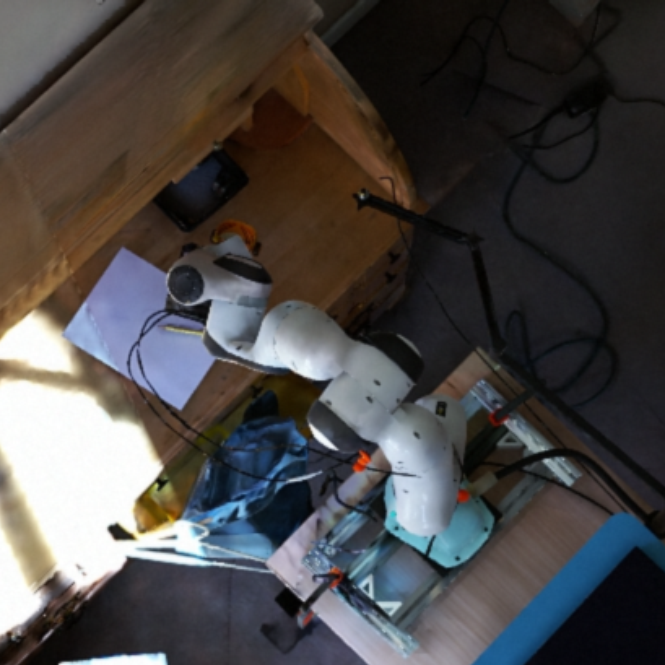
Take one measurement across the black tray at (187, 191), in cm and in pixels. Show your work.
Real size: about 17.5 cm
Edges: (168, 217), (235, 161)
Size in the image = sqrt((235 - 168)^2 + (217 - 161)^2) = 87 px
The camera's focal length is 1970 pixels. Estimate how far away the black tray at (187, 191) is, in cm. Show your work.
Depth = focal length * real size / size in the image = 1970 * 17.5 / 87 = 396.3 cm
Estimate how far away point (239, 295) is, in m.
3.45
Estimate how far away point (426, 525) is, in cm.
346.0
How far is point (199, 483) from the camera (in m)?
3.85
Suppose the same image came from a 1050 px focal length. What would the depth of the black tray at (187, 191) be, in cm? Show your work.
Depth = focal length * real size / size in the image = 1050 * 17.5 / 87 = 211.2 cm
